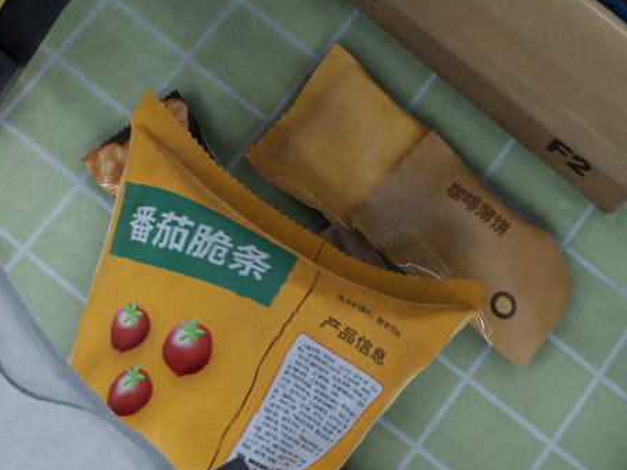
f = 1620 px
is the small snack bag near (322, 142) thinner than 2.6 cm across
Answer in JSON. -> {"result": false}
